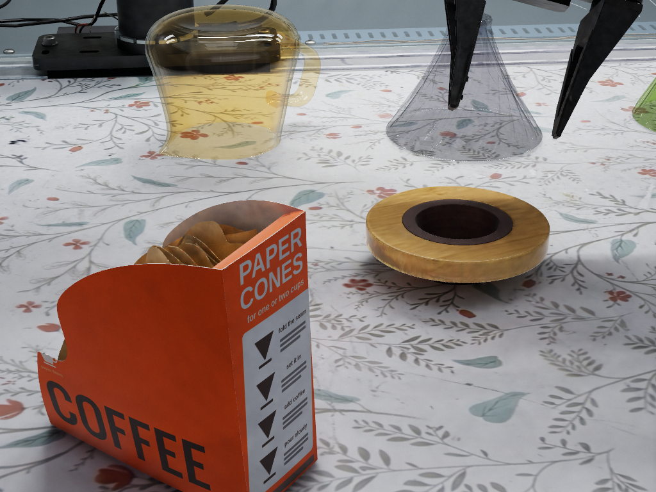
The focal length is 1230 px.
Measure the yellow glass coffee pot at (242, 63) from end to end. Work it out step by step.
True size ≈ 10.9 cm
Edges: (225, 4), (246, 158)
Size in the image = √((246 - 225)² + (158 - 4)²) = 155 px
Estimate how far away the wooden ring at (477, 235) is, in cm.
65.2
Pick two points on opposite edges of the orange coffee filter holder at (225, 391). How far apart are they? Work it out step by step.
True size ≈ 11.6 cm
Edges: (37, 357), (311, 343)
Size in the image = √((311 - 37)² + (357 - 343)²) = 274 px
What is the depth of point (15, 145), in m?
0.84
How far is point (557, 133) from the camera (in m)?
0.68
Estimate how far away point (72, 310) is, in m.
0.47
